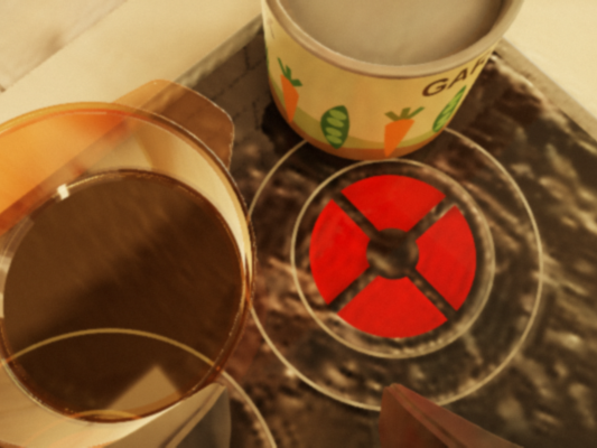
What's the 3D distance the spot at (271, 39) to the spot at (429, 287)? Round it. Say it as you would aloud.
Three inches

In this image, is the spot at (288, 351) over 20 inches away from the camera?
No

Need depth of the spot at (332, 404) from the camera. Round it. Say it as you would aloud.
Six inches

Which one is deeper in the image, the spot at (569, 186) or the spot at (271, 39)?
The spot at (569, 186)

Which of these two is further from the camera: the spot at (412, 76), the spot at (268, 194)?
The spot at (268, 194)

